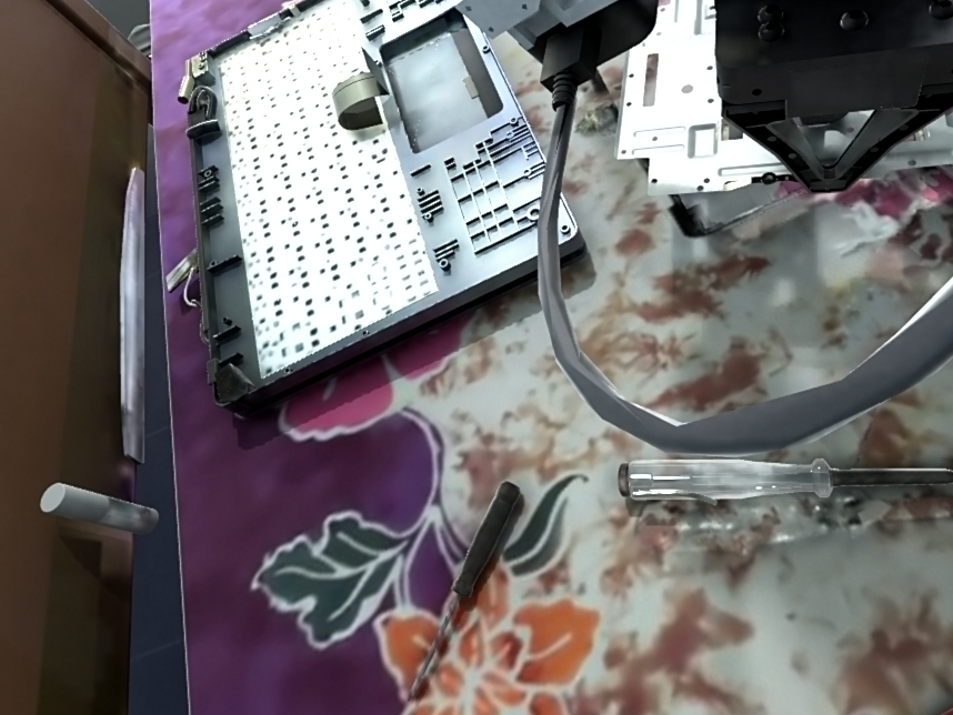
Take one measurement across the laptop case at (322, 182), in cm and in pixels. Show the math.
Real span ≈ 21.5 cm
Endpoints: (196, 243), (513, 92)
Span in pixels = √((513 − 196)² + (243 − 92)²) = 351 px
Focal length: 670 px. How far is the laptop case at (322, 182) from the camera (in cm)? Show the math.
Distance from the camera = focal length × real span / span in pixels = 670 × 21.5 / 351 = 41.0 cm
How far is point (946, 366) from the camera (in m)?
0.279
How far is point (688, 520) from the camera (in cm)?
28.1
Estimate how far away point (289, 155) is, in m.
0.429
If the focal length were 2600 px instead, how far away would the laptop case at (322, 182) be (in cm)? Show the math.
Distance from the camera = focal length × real span / span in pixels = 2600 × 21.5 / 351 = 159.3 cm
